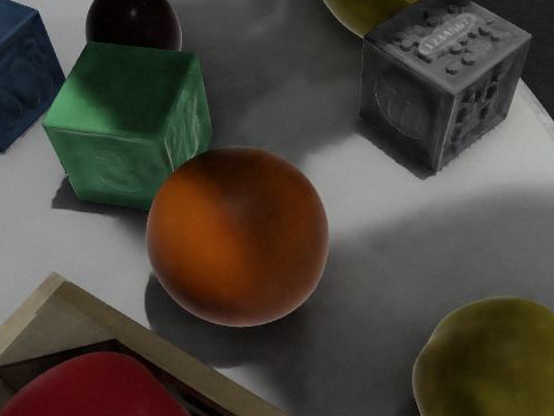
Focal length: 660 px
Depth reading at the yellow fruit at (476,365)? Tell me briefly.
0.208 m.

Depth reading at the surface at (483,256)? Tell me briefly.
0.292 m.

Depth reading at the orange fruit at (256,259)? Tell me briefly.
0.228 m.

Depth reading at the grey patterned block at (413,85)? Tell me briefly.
0.296 m.

